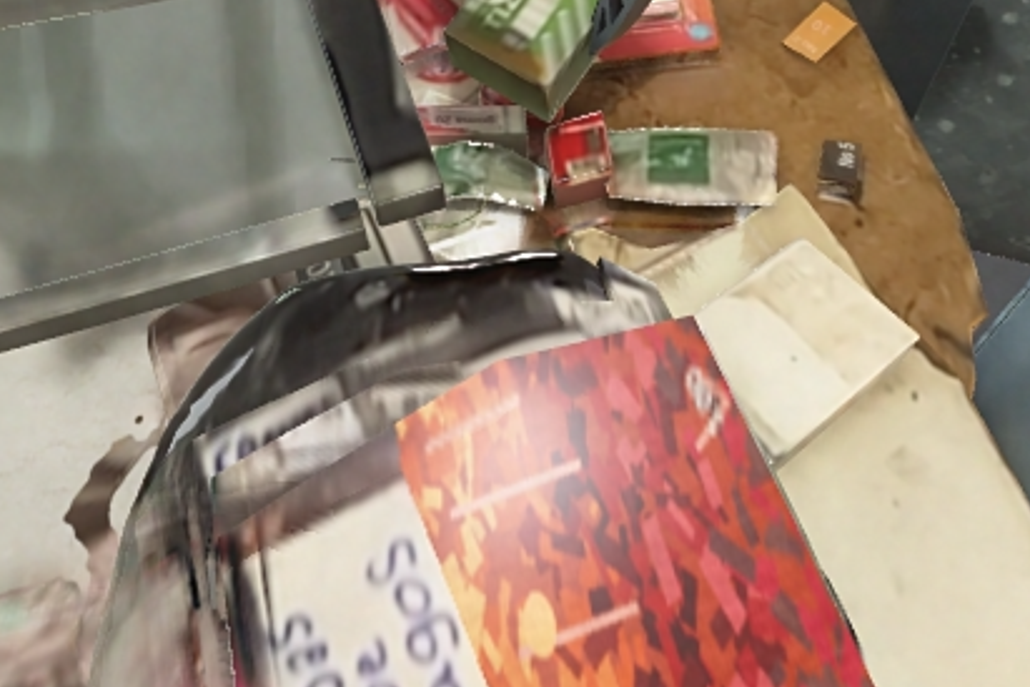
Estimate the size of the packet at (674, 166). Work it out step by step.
True span ≈ 9.3 cm
Edge pixels: (612, 166), (776, 166)
Span in the image = 776 − 612 = 164 px
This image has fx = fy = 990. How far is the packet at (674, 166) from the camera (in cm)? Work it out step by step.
Depth = focal length × true span / span in the image = 990 × 9.3 / 164 = 56.1 cm
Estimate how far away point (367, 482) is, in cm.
38.4
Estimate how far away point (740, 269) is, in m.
0.547
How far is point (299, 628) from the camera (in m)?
0.376
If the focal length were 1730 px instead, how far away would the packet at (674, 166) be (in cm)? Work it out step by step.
Depth = focal length × true span / span in the image = 1730 × 9.3 / 164 = 98.1 cm
